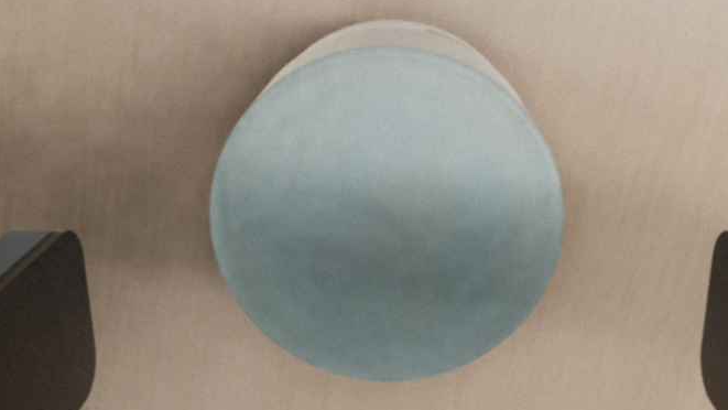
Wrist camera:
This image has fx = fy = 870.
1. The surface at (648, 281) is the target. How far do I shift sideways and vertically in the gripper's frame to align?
Right 0.052 meters; down 0.027 meters.
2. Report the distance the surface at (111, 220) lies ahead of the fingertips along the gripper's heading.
0.066 meters.
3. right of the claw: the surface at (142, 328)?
No.
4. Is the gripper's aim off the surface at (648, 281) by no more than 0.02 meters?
No.
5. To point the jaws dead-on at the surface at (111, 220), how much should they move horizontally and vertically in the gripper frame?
Left 0.059 meters; down 0.014 meters.
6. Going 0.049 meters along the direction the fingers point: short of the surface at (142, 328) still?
Yes.
